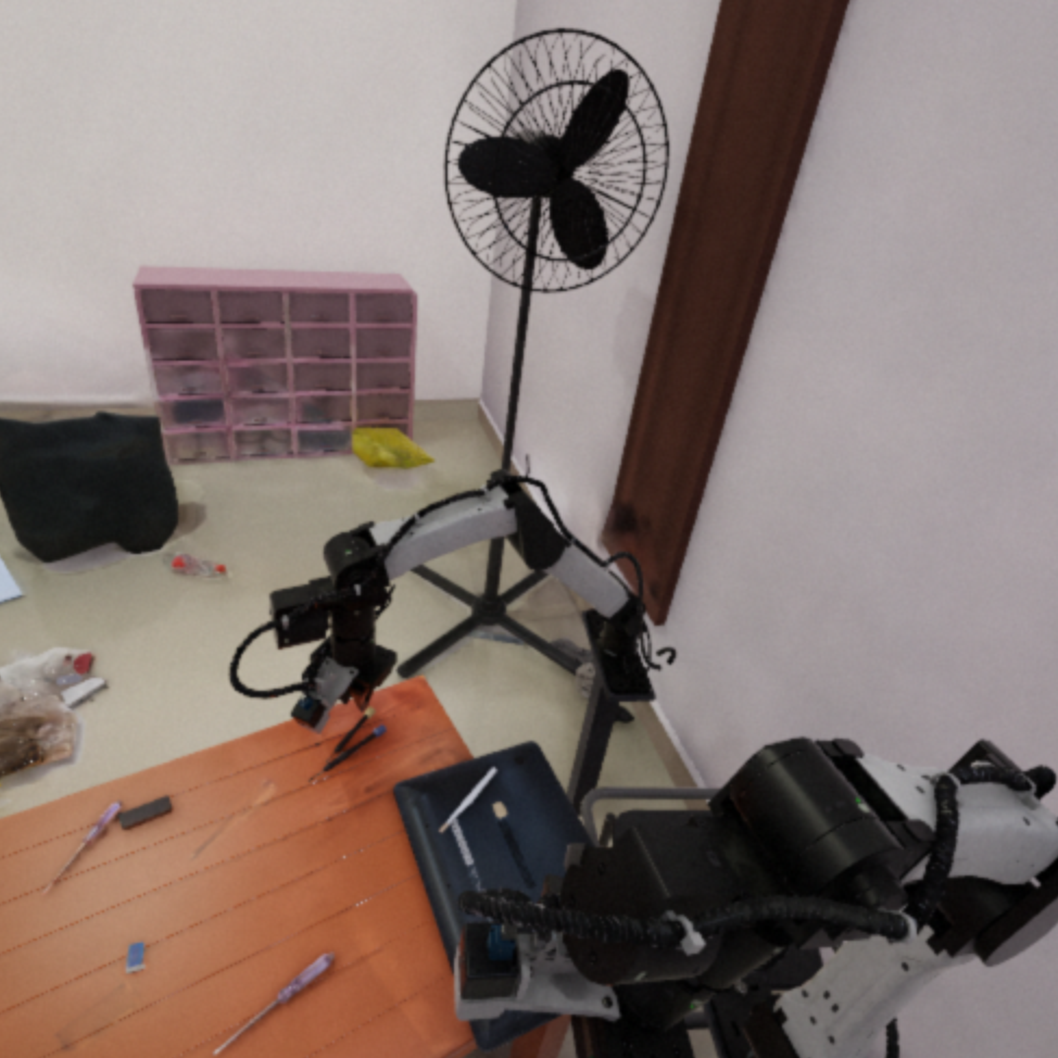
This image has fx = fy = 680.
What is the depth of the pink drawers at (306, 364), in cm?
224.1
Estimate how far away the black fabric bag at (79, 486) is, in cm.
187.3
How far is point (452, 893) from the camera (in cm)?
79.4
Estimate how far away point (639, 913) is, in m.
0.306
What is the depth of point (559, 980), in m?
0.382
